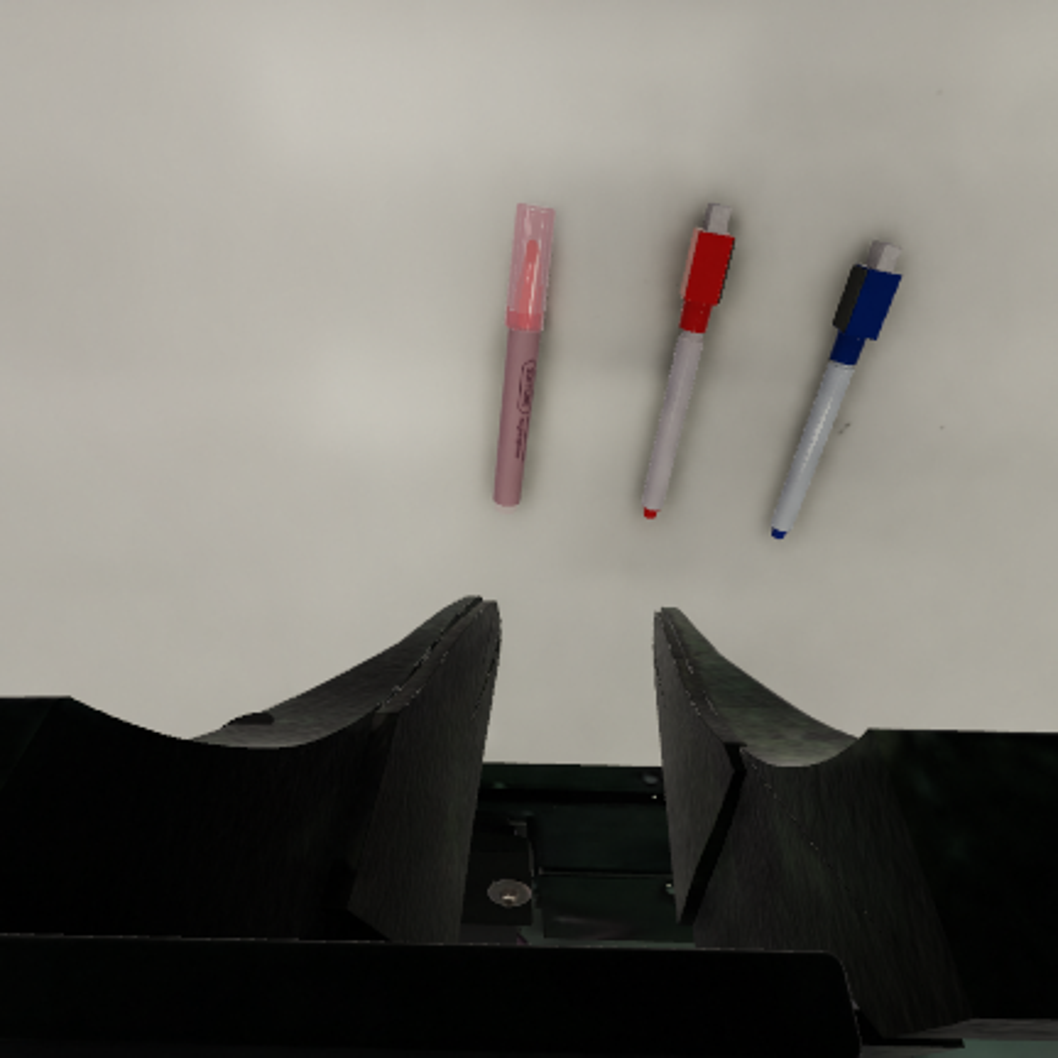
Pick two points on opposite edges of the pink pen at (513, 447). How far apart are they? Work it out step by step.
Real size ≈ 7.2 cm
Edge pixels: (507, 513), (524, 333)
Apparent size = √((524 − 507)² + (513 − 333)²) = 181 px
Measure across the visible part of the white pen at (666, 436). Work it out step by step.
Real size ≈ 7.5 cm
Edge pixels: (646, 517), (692, 333)
Apparent size = √((692 − 646)² + (517 − 333)²) = 190 px
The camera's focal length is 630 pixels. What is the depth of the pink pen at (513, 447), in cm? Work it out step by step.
Depth = focal length × real size / apparent size = 630 × 7.2 / 181 = 25.1 cm
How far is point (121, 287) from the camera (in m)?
0.226
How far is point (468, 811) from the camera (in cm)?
12.3
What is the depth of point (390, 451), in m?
0.256
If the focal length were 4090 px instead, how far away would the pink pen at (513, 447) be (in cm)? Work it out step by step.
Depth = focal length × real size / apparent size = 4090 × 7.2 / 181 = 162.7 cm
